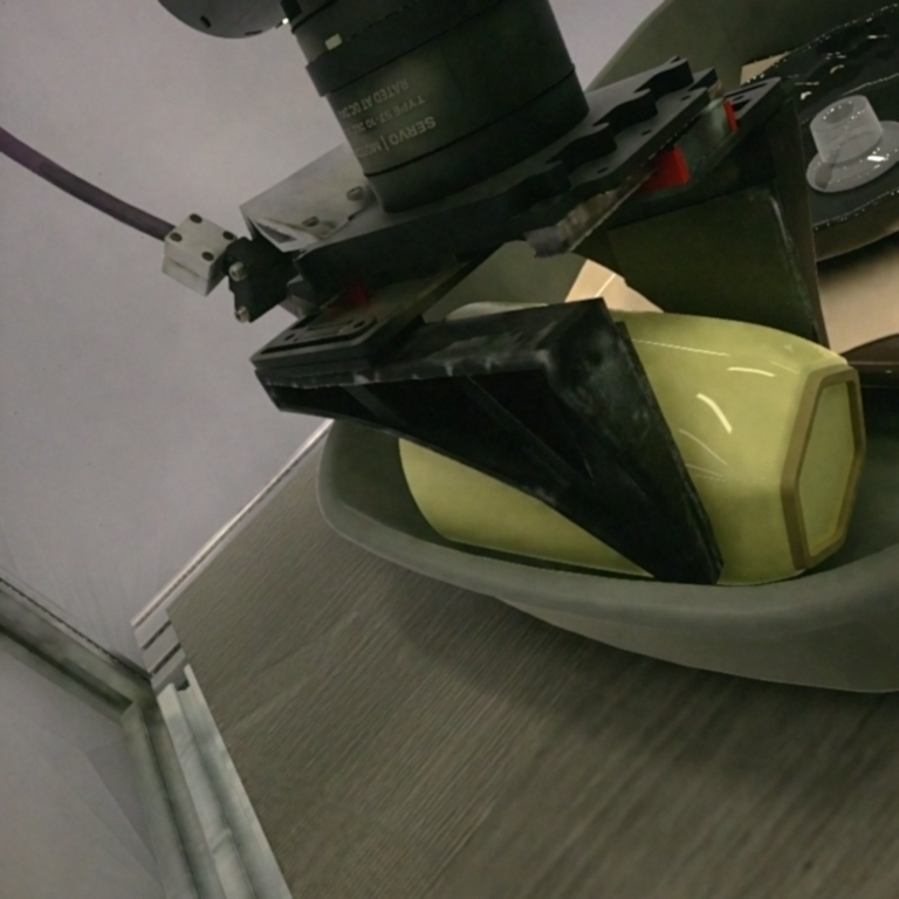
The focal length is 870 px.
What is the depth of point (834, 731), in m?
0.22
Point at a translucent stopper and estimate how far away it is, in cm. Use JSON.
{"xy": [862, 139], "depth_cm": 33.2}
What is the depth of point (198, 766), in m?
0.38
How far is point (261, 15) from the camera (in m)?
0.25
